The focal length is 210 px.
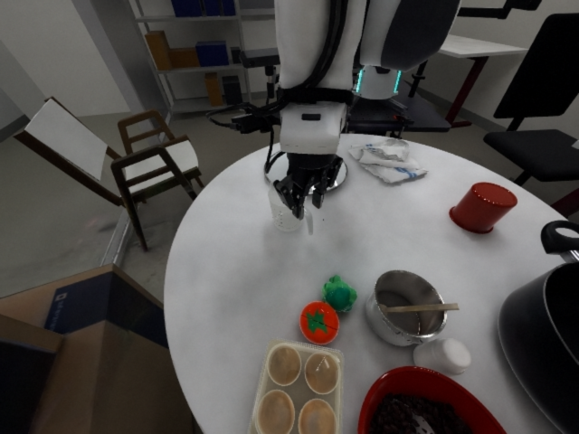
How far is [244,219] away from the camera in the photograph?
504 mm

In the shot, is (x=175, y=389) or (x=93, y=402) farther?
(x=175, y=389)

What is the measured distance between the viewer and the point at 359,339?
0.329 meters

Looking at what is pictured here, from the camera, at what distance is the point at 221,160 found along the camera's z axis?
2059mm

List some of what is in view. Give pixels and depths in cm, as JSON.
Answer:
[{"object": "red mug", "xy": [477, 218], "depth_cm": 44.9}, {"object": "white tea towel", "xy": [399, 148], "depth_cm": 66.1}, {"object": "swivel chair", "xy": [541, 159], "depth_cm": 112.7}, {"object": "wooden chair", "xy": [43, 127], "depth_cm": 89.3}, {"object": "red bowl", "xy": [431, 380], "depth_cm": 25.6}]

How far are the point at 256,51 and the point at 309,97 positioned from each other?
524mm

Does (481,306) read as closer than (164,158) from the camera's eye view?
Yes

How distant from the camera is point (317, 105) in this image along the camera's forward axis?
230 millimetres

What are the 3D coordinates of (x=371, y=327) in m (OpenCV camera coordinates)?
(0.132, 0.179, 0.340)

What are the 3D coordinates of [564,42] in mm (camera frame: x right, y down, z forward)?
(1413, -901, 1082)

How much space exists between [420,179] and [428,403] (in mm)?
523

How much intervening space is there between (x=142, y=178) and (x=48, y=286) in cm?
58.9

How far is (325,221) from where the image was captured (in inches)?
19.60

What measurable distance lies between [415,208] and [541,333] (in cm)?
31.5

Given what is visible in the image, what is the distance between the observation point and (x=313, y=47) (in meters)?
0.195

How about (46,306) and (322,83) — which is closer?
(322,83)

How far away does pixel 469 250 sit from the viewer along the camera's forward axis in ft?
1.435

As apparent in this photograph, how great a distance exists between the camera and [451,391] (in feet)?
0.817
